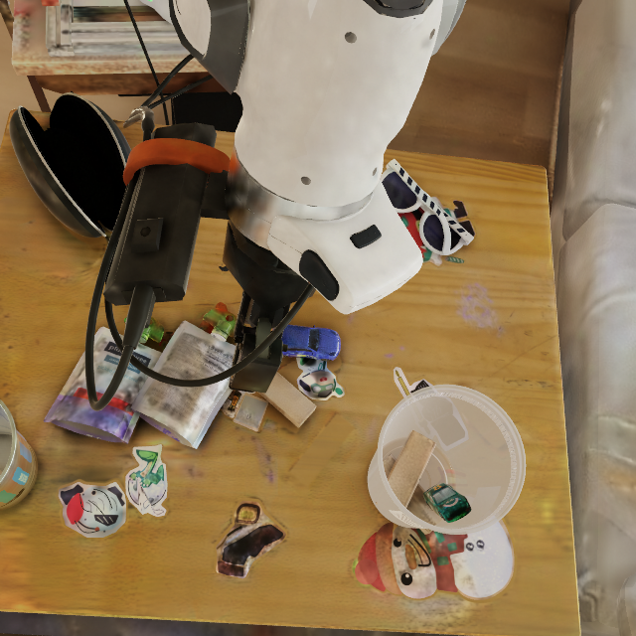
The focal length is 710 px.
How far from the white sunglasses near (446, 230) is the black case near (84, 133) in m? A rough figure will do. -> Around 0.41 metres
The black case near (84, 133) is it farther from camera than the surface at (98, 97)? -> Nope
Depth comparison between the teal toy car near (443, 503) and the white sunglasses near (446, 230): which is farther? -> The white sunglasses
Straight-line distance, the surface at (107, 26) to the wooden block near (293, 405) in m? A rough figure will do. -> Around 0.75 metres
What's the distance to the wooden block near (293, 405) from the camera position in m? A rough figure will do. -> Around 0.68 metres
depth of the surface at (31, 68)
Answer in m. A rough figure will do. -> Around 1.11 metres
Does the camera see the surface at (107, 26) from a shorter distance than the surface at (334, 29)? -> Nope
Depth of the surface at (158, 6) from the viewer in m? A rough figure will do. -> Around 1.10 metres
